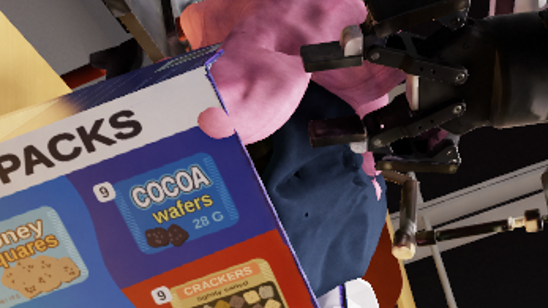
Q1. how far is the surface at (403, 128) from the surface at (507, 125) in real life
Give it in centimeters.
A1. About 6.9cm

Q2. Which one is less deep in the scene, the surface at (267, 149) or the surface at (507, 125)?
A2. The surface at (507, 125)

Q3. Give me the depth of the surface at (240, 270). Give it in centimeters.
A3. About 57.9cm

Q4. How much distance separates the camera from the surface at (296, 150) (centimeters)?
A4. About 60.6cm

Q5. Tell me how far it is between the surface at (267, 149) and the surface at (240, 270). Give it in centimeters.
A5. About 11.9cm

Q6. Camera distance of the surface at (250, 304) (centimeters)?
A6. About 58.7cm

